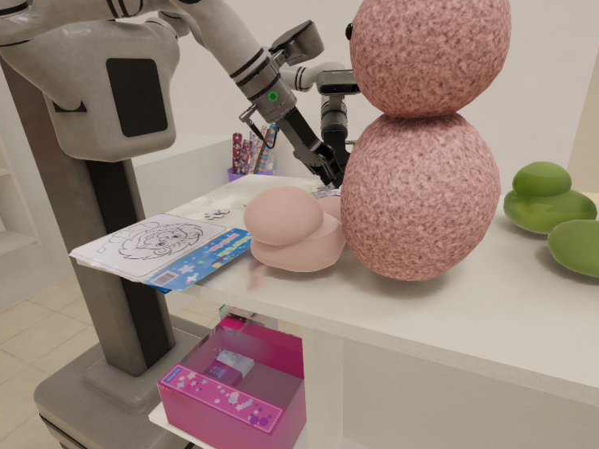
Measure the straight-line distance from the pink toy @ 432,204 to the green toy @ 538,211. Tell me briefly.
~23.1cm
In three-dimensional space, how far apart are the wrapped puzzle @ 182,245 and the point at 183,261? Tell me briefly.
Around 4.1cm, point to point.
What's the z-distance of the green toy @ 538,211 from the camera? Tell me briefly.
Around 40.0cm.
does the camera sit more than 14cm from the pink toy @ 432,204
Write 1 for yes and 0 for no.
1
closest to cam between the point at 444,35 and the wrapped puzzle @ 182,245? Answer in a sentence.
The point at 444,35 is closer.
How far back from the lens is the point at 119,395? Tell me briefly.
101.7cm.
Guess how far the point at 453,176 is from the lens. Tell me briefly.
Roughly 25.4cm.
